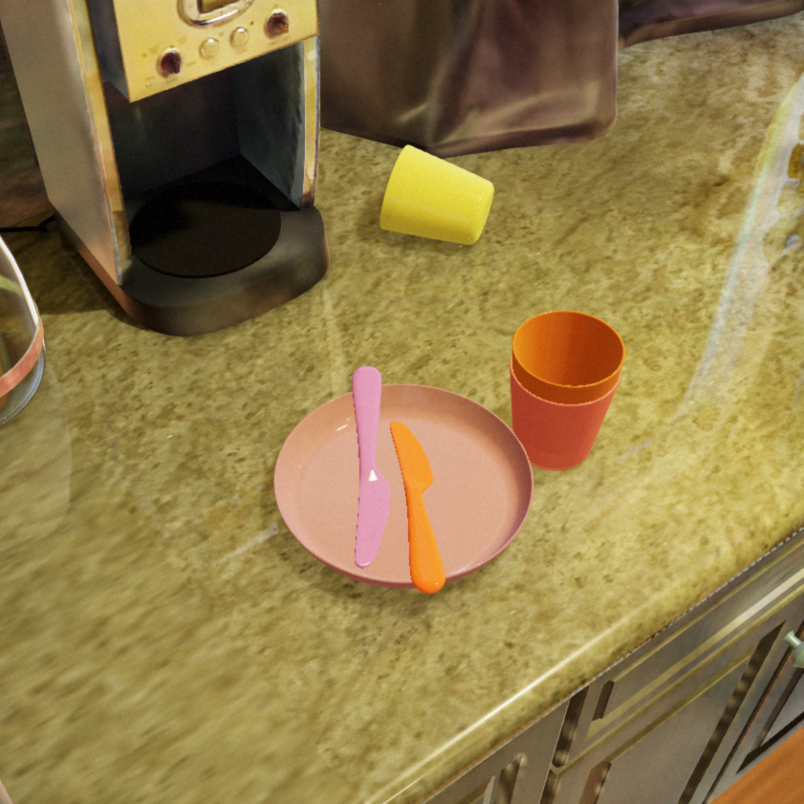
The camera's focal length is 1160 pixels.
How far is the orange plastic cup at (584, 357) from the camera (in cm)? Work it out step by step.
Physical span ≈ 7.7 cm
Opposite edges: (512, 357), (625, 357)
Span in pixels = 625 - 512 = 113 px
Distance from the camera = focal length · physical span / span in pixels = 1160 · 7.7 / 113 = 79.0 cm
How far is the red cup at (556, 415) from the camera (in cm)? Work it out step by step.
Physical span ≈ 6.4 cm
Opposite edges: (511, 409), (602, 422)
Span in pixels = √((602 - 511)² + (422 - 409)²) = 92 px
Distance from the camera = focal length · physical span / span in pixels = 1160 · 6.4 / 92 = 80.7 cm
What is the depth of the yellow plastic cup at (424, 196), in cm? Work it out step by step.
Physical span ≈ 9.2 cm
Opposite edges: (388, 184), (487, 217)
Span in pixels = √((487 - 388)² + (217 - 184)²) = 104 px
Distance from the camera = focal length · physical span / span in pixels = 1160 · 9.2 / 104 = 102.6 cm
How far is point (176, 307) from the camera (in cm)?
95.7
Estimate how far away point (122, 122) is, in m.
1.003
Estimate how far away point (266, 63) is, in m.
0.963
